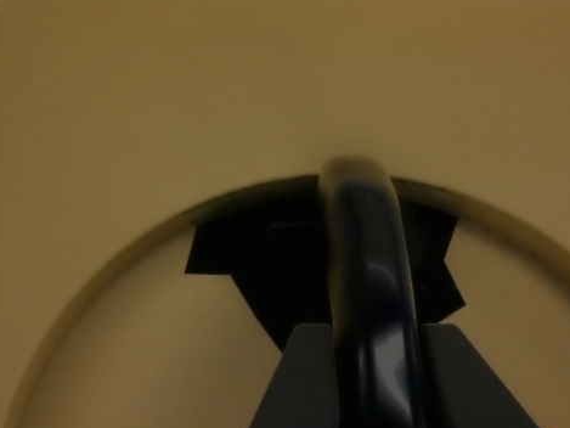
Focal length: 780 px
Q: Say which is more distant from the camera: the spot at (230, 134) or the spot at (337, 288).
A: The spot at (230, 134) is further.
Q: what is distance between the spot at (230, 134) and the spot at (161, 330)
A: Somewhere around 1.5 inches.
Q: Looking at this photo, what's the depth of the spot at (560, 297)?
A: Its depth is about 5.8 inches.
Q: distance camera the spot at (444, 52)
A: Roughly 6.2 inches.
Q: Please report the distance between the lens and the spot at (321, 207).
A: Roughly 4.5 inches.
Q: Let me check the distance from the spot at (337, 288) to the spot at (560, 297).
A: Looks like 2.8 inches.
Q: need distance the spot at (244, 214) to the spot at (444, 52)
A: That's roughly 2.0 inches.
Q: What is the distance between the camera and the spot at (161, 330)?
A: The spot at (161, 330) sits about 5.6 inches away.
